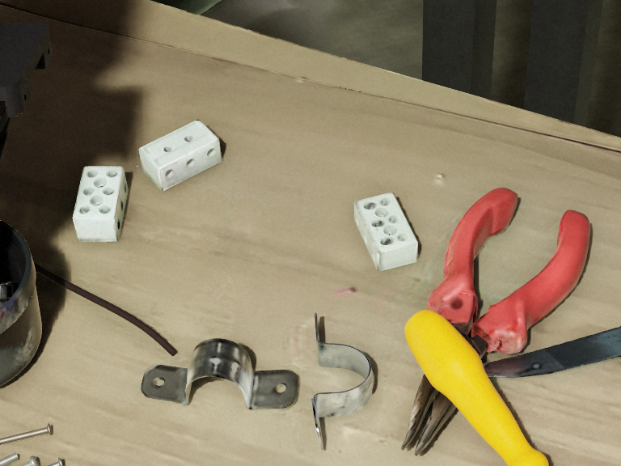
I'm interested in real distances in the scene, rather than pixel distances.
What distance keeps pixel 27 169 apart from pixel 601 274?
304mm

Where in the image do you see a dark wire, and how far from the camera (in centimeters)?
[118,312], 63.1 centimeters

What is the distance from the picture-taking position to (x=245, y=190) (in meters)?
0.69

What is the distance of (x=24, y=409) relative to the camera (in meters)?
0.60

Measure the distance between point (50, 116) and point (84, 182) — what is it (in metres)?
0.08

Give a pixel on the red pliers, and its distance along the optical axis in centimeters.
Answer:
(537, 293), 61.1 centimeters

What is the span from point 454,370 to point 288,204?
0.525 feet

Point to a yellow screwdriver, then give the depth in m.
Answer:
(437, 360), 0.566 m

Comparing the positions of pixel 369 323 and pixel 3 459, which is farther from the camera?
pixel 369 323

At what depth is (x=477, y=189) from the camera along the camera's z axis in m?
0.69

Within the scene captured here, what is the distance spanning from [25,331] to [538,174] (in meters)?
0.27

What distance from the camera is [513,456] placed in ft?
1.79

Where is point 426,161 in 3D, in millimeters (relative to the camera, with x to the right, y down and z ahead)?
(61, -38, 703)

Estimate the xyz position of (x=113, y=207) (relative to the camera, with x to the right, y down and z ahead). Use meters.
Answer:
(-0.098, -0.013, 0.664)

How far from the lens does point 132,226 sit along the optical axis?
2.232ft

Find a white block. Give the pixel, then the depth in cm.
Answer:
(192, 141), 69.6 cm

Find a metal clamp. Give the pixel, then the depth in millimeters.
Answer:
[209,352], 590 millimeters

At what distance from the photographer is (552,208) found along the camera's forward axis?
0.68 meters

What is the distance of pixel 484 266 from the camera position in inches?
25.60

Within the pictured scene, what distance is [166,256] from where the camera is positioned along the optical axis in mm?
665

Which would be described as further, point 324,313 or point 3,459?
point 324,313
